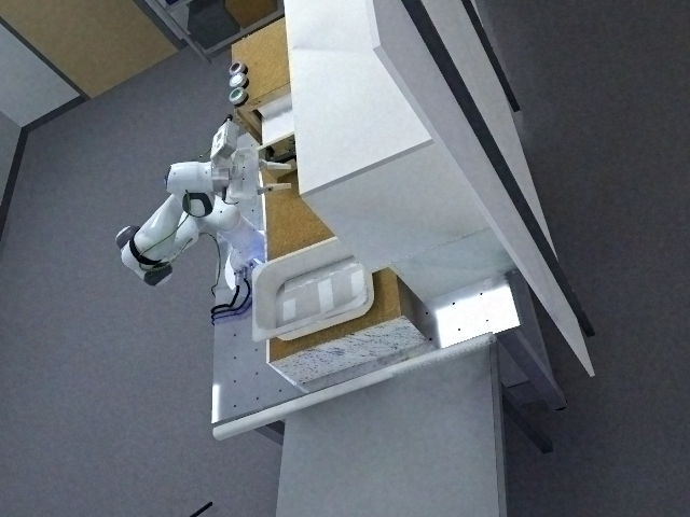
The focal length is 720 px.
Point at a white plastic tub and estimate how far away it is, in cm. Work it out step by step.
Pixel: (316, 304)
Edges: (293, 252), (320, 330)
Apparent size = √((320 - 293)² + (330 - 252)²) = 83 px
True size ≈ 28.2 cm
Depth = focal length · true size / apparent size = 720 · 28.2 / 83 = 244.6 cm
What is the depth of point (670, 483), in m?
2.513
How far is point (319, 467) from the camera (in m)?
2.278
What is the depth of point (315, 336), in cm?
230.3
